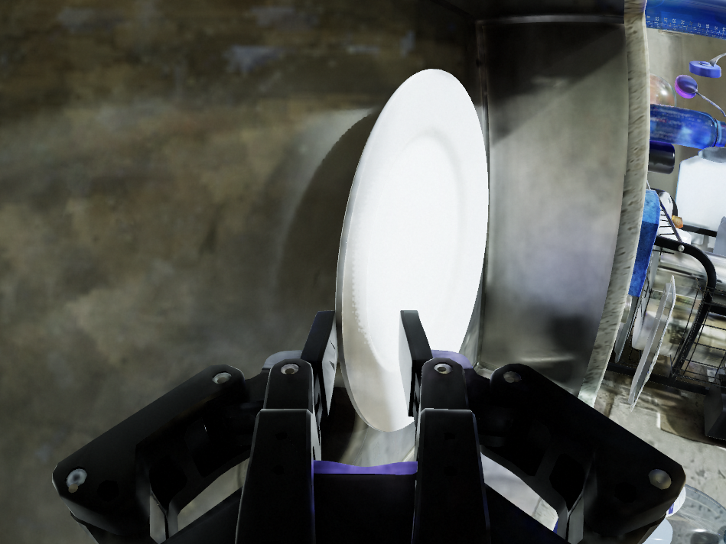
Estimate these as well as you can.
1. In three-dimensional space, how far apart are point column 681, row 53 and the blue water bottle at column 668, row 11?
0.604 meters
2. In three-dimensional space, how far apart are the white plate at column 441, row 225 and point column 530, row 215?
0.128 meters
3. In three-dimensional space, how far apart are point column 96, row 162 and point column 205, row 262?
0.056 meters
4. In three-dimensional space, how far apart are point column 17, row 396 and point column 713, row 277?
0.637 meters
